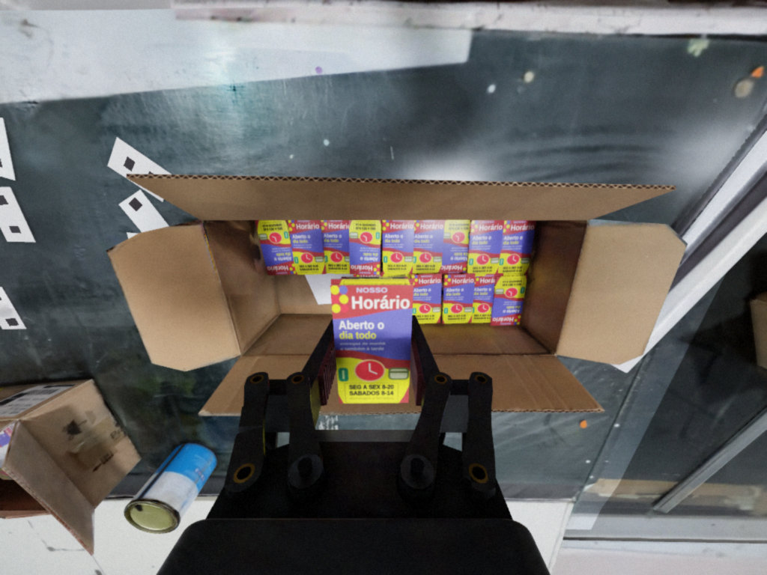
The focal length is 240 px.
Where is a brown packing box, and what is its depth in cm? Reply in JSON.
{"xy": [617, 293], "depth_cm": 28.8}
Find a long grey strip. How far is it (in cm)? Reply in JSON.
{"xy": [753, 426], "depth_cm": 55.1}
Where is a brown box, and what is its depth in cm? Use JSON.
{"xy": [65, 479], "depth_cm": 46.2}
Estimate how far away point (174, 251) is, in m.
0.272
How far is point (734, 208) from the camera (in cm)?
38.8
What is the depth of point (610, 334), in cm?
30.6
